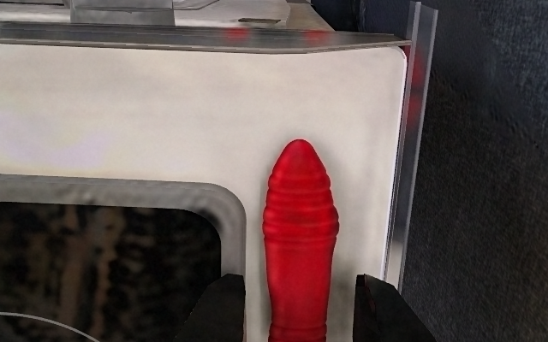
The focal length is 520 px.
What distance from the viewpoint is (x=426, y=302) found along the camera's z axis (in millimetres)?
524

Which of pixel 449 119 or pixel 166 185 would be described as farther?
pixel 449 119

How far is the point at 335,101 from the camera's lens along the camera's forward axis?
16.2 cm

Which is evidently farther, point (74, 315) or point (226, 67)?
point (74, 315)

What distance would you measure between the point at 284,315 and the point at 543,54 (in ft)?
0.865

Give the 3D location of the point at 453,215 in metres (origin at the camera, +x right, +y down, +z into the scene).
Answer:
(0.159, 0.039, 0.464)

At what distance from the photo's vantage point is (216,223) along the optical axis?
171 mm

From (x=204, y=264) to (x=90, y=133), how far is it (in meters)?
0.057

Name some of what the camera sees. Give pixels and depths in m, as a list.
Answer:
- kitchen utensil (300, 183): 0.156 m

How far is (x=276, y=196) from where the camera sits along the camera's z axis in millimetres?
159

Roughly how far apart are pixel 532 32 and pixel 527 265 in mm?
154

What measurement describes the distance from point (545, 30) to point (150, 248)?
28.8cm

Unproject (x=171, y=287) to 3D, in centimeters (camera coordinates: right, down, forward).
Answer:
(-3.5, 4.0, 18.0)

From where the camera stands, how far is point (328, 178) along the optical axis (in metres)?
0.161

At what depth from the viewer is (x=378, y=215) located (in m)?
0.176

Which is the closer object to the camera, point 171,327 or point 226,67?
point 226,67

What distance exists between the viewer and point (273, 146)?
6.57 inches

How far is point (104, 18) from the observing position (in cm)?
19.5
